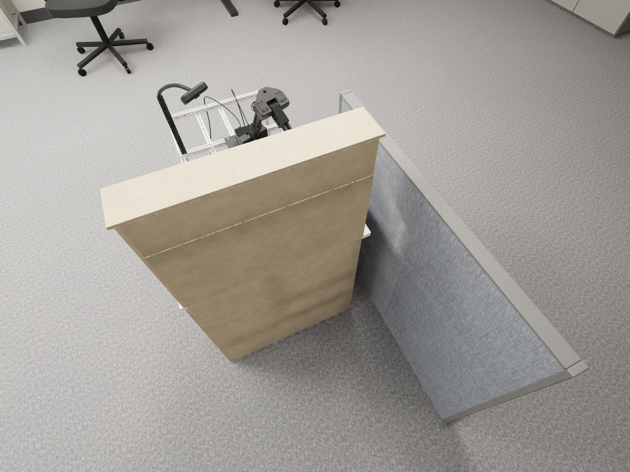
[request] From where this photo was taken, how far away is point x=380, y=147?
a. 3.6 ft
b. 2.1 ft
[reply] a
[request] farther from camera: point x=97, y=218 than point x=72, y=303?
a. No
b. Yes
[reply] b
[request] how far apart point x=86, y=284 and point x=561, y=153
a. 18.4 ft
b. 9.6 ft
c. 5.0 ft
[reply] b
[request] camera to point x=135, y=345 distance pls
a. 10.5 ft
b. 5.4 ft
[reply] b
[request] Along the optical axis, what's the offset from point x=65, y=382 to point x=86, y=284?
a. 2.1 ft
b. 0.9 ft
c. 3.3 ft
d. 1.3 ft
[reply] b
